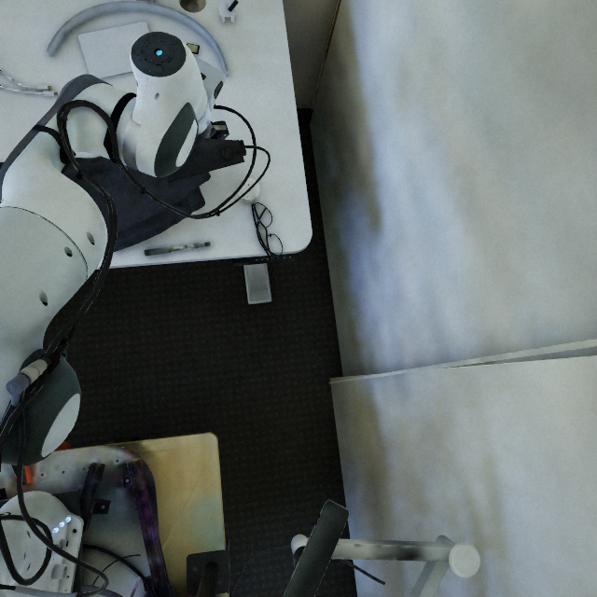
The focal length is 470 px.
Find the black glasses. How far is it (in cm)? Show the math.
Position in the image: (275, 245)
Edge pixels: (256, 202), (276, 258)
Span in the image = sqrt((276 - 256)^2 + (258 - 202)^2) = 59 px
Physical span: about 13.8 cm
Distance from the camera = focal length * physical span / span in the image = 470 * 13.8 / 59 = 109.9 cm
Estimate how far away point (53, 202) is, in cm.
47.0
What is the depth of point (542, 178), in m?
0.564
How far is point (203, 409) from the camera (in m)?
1.709
